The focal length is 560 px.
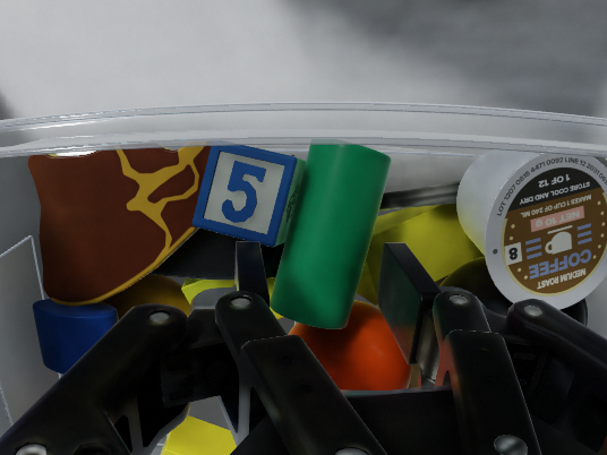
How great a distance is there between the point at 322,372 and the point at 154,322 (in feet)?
0.132

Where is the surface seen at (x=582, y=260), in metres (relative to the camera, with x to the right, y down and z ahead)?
(0.088, 0.010, 0.160)

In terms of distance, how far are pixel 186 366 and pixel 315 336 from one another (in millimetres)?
88

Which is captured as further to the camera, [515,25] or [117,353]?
[515,25]

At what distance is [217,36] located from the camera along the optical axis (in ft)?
0.667

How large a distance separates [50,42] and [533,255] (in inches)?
7.59

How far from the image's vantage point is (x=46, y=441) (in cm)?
7.6

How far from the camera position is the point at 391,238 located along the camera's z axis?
7.97 inches

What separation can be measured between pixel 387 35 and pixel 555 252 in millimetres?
103

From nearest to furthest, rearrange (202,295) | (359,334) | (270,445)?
(270,445)
(202,295)
(359,334)

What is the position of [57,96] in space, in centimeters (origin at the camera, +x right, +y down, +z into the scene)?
(-9.9, -5.5, 20.8)

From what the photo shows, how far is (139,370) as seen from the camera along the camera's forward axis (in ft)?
0.331

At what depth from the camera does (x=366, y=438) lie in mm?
79

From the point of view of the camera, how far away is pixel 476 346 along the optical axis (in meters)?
0.105

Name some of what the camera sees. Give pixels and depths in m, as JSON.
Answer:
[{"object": "green block", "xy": [330, 202], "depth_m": 0.177}]

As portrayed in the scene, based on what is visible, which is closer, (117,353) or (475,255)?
(117,353)

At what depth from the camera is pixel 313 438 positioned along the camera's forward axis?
78 mm

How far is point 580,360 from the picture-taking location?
0.113m
